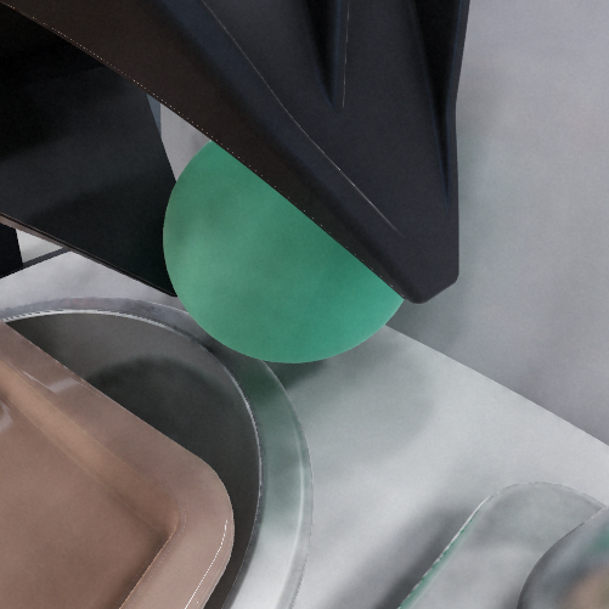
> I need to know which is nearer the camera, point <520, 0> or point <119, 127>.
point <520, 0>
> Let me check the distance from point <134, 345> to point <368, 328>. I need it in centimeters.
8.9 cm
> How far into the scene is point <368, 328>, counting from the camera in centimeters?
9.5 cm
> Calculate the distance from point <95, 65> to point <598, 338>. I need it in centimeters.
14.9 cm
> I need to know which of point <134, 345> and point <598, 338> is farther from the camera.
point <134, 345>
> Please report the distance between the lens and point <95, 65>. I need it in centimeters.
10.6 cm
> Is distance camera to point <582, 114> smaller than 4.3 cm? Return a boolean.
false
